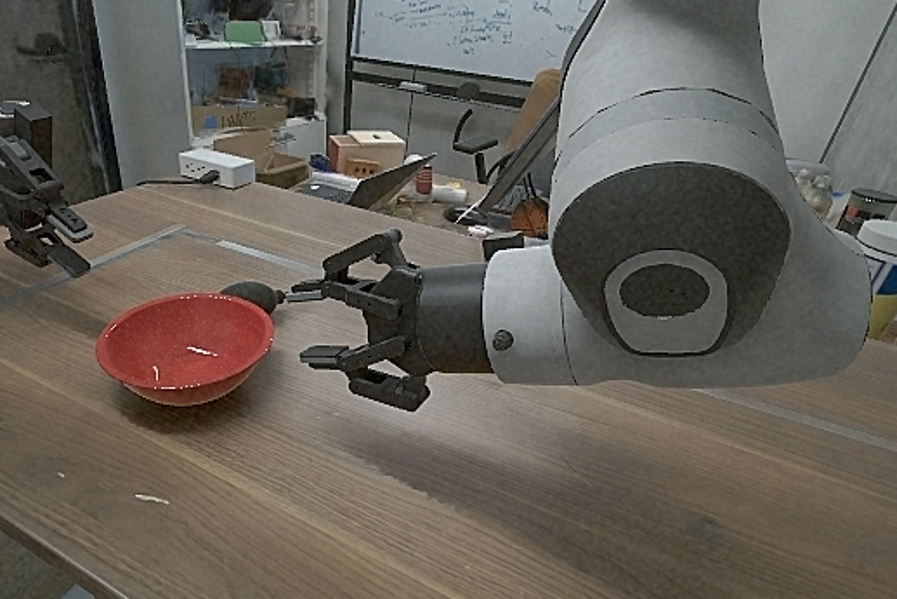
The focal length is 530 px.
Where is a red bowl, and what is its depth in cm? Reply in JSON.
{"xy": [136, 344], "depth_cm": 54.4}
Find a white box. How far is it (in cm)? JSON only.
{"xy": [209, 160], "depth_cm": 105.4}
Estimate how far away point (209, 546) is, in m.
0.387
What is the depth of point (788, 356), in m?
0.249
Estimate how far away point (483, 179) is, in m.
2.137
